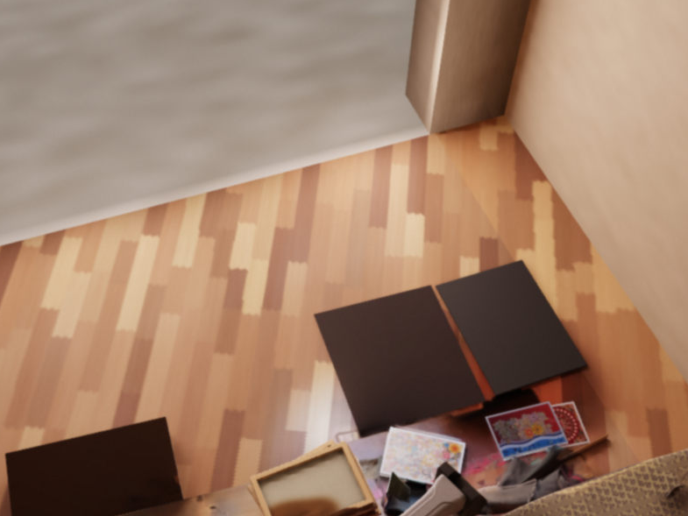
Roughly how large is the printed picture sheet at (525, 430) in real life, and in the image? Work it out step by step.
Real size ≈ 24.4 cm
Edges: (493, 438), (580, 419)
Size in pixels = √((580 − 493)² + (438 − 419)²) = 89 px
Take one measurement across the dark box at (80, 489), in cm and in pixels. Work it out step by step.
Real size ≈ 39.2 cm
Edges: (10, 506), (176, 468)
Size in pixels = √((176 − 10)² + (506 − 468)²) = 170 px
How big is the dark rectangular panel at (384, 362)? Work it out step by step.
Real size ≈ 35.4 cm
Edges: (339, 380), (455, 336)
Size in pixels = √((455 − 339)² + (380 − 336)²) = 124 px
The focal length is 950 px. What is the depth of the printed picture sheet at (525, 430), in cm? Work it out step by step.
Depth = focal length × real size / size in pixels = 950 × 24.4 / 89 = 260.4 cm
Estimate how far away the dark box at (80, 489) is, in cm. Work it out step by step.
Depth = focal length × real size / size in pixels = 950 × 39.2 / 170 = 219.1 cm
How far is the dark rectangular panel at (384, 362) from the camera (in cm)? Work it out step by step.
Depth = focal length × real size / size in pixels = 950 × 35.4 / 124 = 271.2 cm
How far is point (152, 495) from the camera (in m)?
2.256
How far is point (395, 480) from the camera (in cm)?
230.9
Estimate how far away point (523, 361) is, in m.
2.599
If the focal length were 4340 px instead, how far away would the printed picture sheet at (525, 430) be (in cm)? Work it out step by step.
Depth = focal length × real size / size in pixels = 4340 × 24.4 / 89 = 1189.8 cm
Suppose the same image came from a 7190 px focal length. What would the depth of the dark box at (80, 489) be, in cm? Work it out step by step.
Depth = focal length × real size / size in pixels = 7190 × 39.2 / 170 = 1657.9 cm
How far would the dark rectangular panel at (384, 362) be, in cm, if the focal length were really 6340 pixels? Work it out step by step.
Depth = focal length × real size / size in pixels = 6340 × 35.4 / 124 = 1810.0 cm
